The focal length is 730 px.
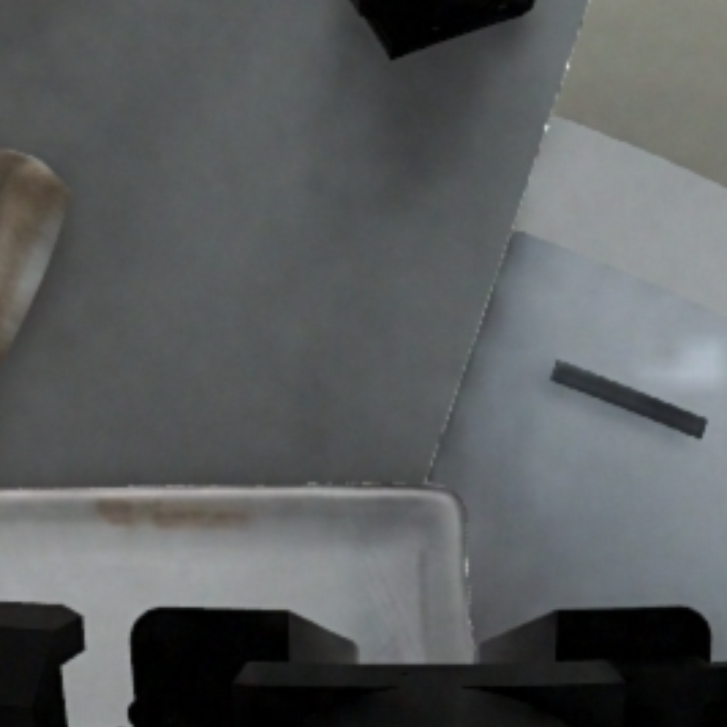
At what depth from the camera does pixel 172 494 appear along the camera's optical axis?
24.0cm

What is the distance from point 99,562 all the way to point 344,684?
0.642 feet

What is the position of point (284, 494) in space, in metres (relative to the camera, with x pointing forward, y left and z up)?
(0.239, 0.026, -0.043)

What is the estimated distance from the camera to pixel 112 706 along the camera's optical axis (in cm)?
24.0

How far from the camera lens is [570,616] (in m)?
0.113

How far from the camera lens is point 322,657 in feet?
0.445

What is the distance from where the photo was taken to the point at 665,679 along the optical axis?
0.305ft

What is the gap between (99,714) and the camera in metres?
0.239

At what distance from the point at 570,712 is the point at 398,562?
16.9 centimetres

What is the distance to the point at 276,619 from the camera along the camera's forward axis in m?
0.115

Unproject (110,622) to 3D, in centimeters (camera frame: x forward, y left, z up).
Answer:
(24.5, 9.4, -9.1)

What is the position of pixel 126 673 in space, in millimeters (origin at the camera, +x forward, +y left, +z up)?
(242, 89, -111)

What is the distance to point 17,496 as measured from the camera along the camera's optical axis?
0.795 ft

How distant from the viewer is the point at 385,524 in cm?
24.3
